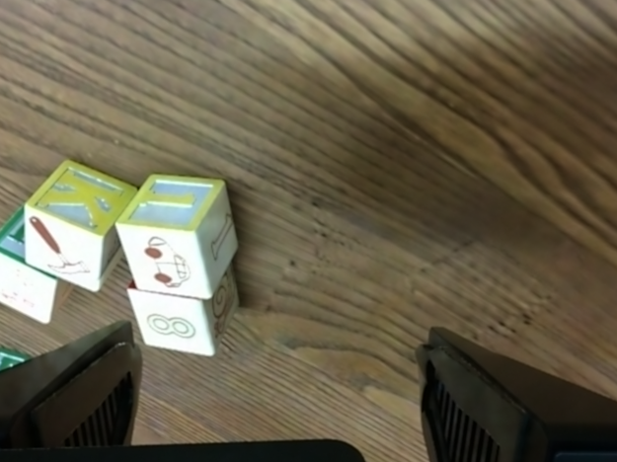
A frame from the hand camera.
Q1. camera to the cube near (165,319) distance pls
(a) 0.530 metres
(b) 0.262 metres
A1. (b)

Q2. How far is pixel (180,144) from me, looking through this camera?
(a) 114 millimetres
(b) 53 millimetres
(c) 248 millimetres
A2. (c)

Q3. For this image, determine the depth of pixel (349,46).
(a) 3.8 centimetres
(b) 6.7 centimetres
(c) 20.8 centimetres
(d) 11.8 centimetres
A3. (c)

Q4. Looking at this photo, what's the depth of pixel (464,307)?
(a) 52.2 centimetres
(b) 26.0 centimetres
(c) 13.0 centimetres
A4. (b)

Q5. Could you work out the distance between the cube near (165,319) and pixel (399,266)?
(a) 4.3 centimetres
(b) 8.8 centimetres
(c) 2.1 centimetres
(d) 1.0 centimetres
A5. (b)

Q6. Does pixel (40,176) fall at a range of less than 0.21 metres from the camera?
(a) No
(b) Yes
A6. (a)

